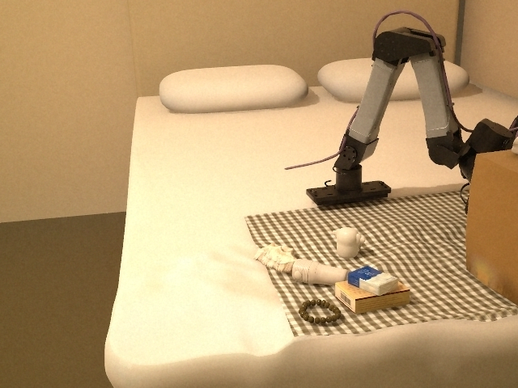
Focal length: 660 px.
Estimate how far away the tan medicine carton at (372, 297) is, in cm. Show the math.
Real size ≈ 12.8 cm
Endpoints: (335, 297), (409, 298)
Size in pixels = √((409 − 335)² + (298 − 297)²) = 74 px
Distance from the camera = focal length × real size / size in pixels = 660 × 12.8 / 74 = 114.2 cm
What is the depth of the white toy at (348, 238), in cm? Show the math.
Real size ≈ 6.4 cm
Endpoints: (346, 227), (353, 257)
Size in pixels = √((353 − 346)² + (257 − 227)²) = 31 px
Distance from the camera = focal length × real size / size in pixels = 660 × 6.4 / 31 = 136.3 cm
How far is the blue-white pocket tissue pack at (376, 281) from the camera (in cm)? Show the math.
Real size ≈ 8.0 cm
Endpoints: (350, 271), (394, 289)
Size in pixels = √((394 − 350)² + (289 − 271)²) = 48 px
Distance from the camera = focal length × real size / size in pixels = 660 × 8.0 / 48 = 110.0 cm
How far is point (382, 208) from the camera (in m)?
1.579
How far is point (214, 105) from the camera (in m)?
2.527
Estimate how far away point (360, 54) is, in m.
2.992
